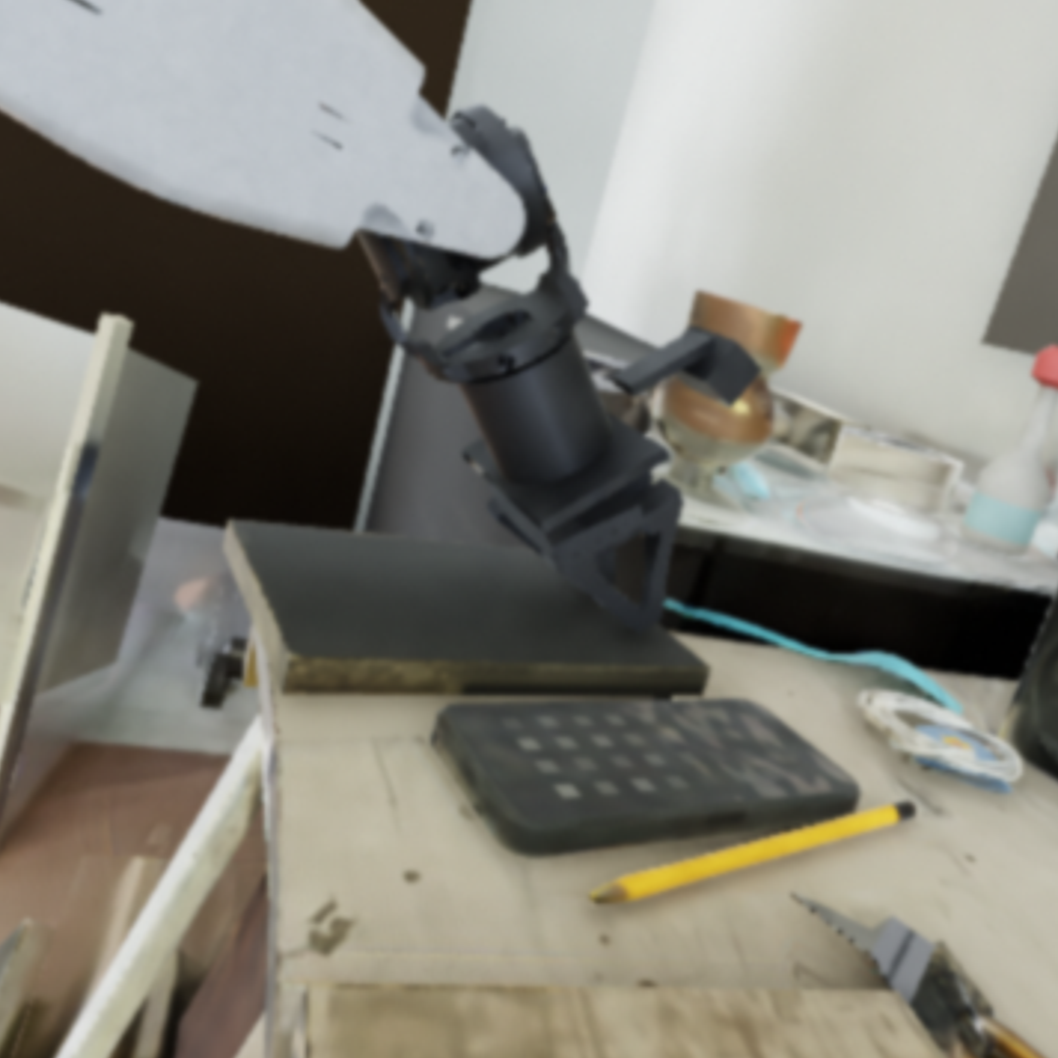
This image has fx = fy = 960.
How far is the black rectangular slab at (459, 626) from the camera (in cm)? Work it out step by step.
True span ~ 20.8 cm
Edge pixels: (247, 605), (689, 649)
Apparent span = sqrt((689 - 247)**2 + (649 - 605)**2) = 444 px
Distance = focal length * true span / apparent span = 960 * 20.8 / 444 = 45.0 cm
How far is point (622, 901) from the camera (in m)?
0.30
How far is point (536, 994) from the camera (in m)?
0.23
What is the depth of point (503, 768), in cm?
33.3
